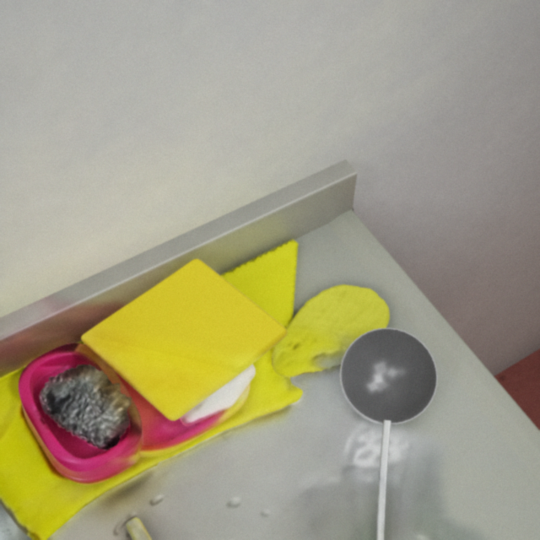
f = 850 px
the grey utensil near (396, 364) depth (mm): 778
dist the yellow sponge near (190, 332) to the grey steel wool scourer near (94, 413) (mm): 105
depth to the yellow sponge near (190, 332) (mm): 738
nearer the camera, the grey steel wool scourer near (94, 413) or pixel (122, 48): pixel (122, 48)
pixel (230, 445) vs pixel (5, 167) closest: pixel (5, 167)
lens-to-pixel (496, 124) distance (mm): 990
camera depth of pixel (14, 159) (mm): 608
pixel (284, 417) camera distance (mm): 762
